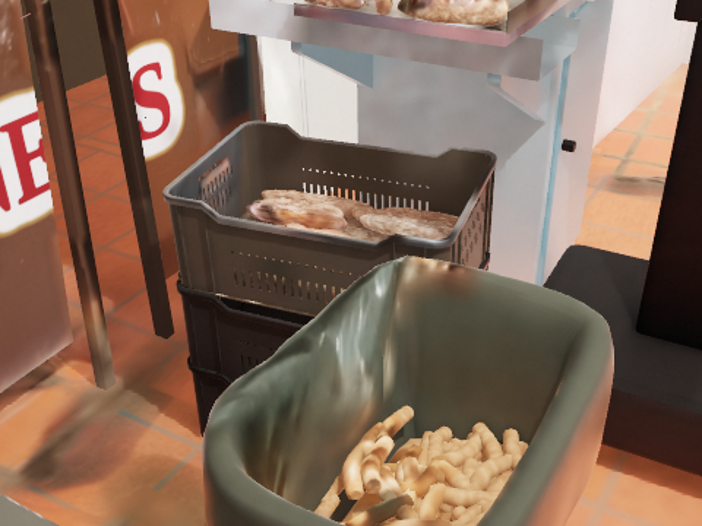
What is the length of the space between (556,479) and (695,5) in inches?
38.12

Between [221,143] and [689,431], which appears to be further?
[221,143]

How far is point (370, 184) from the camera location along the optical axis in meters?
1.942

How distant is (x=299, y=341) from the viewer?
120.7cm

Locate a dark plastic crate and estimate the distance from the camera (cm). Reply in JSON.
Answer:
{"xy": [199, 227], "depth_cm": 168.2}

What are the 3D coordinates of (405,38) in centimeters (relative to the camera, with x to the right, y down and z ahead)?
(11.4, -46.7, 176.3)

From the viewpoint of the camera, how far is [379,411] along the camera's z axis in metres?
1.400

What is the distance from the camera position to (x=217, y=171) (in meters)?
1.871

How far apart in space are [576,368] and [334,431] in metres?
0.366

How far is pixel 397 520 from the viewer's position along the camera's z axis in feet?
4.018

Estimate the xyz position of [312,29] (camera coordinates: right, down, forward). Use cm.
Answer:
(-8.6, -51.4, 186.8)

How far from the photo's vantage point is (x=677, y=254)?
1791mm

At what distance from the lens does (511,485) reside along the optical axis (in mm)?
974

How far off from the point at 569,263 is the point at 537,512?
1.307m

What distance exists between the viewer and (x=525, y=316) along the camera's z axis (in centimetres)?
130.8

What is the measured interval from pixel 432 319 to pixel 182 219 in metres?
0.583

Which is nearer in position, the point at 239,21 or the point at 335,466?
the point at 335,466

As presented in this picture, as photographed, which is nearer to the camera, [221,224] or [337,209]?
[221,224]
